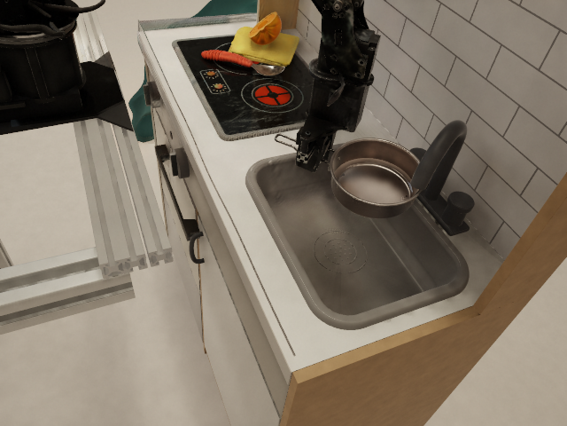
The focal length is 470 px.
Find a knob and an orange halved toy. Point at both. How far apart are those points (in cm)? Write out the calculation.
Knob: pixel (153, 99), depth ≈ 74.1 cm
Orange halved toy: pixel (274, 23), depth ≈ 73.3 cm
Difference across the image ≈ 22.5 cm
Depth difference = 74.1 - 73.3 = 0.8 cm
Total distance = sqrt(difference across the image^2 + depth difference^2) = sqrt(22.5^2 + 0.8^2) = 22.5 cm
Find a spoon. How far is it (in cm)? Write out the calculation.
Position in the image: (208, 55)
Opposite edges: (202, 51), (280, 73)
Size in pixels = sqrt((280 - 202)^2 + (73 - 51)^2) = 81 px
Real size ≈ 12.7 cm
Depth = focal length * real size / size in pixels = 470 * 12.7 / 81 = 73.7 cm
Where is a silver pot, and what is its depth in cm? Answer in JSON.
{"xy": [365, 166], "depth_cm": 50.8}
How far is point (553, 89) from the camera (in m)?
0.407
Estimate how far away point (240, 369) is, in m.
0.615
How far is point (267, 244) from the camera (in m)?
0.487
